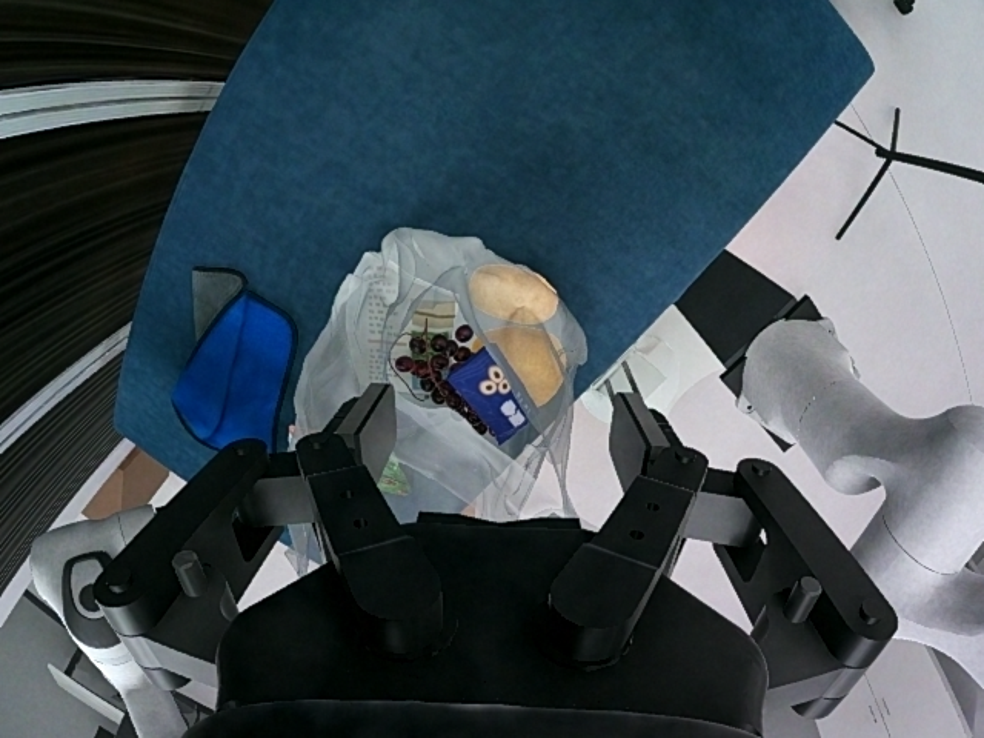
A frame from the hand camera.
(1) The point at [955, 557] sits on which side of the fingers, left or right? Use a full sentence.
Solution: Relative to the gripper, the point at [955, 557] is on the right.
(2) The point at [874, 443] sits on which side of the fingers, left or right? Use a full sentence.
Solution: Relative to the gripper, the point at [874, 443] is on the right.
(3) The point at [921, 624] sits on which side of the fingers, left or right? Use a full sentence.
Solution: Relative to the gripper, the point at [921, 624] is on the right.
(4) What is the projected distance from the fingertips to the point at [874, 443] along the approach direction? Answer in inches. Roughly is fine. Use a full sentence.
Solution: Only counting the approach direction, the point at [874, 443] is forward of the fingertip plane by 7 inches.
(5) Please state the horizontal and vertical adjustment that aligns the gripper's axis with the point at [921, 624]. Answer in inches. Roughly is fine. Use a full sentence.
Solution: It's 14 inches to the right and 9 inches down in the gripper's frame.
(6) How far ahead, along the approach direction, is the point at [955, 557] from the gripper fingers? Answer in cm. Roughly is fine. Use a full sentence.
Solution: In the pointing direction, the distance still to close between the jaws and the point at [955, 557] is 5 centimetres.
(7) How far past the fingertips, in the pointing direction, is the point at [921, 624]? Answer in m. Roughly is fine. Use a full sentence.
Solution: Counting only the direction the gripper points, the point at [921, 624] is ahead of the jaw tips by 0.03 metres.
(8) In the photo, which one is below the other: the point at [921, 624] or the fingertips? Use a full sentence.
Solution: The point at [921, 624] appears below the fingertips in the photo.
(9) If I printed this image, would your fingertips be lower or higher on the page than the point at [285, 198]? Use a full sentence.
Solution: In the image, the fingertips appear lower than the point at [285, 198].
